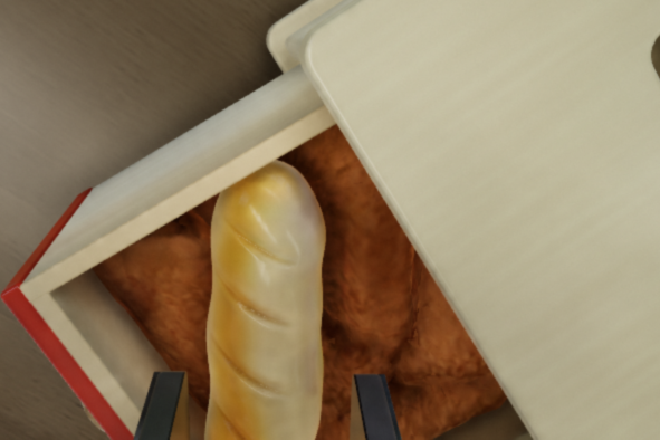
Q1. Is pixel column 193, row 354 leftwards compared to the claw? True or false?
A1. true

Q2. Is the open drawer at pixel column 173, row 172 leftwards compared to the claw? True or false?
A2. true

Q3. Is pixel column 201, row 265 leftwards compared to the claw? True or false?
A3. true

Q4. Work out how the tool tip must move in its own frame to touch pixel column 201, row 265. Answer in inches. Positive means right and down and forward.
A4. [-0.8, -0.8, 1.5]

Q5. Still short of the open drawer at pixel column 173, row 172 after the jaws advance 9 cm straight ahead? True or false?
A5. false

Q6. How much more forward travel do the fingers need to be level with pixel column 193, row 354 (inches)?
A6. 1.7

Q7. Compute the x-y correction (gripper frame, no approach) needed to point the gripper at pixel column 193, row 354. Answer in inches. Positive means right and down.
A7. [-0.9, 0.4]

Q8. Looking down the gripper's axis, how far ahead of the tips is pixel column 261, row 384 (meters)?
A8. 0.018

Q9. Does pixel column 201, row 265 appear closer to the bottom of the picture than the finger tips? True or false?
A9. false

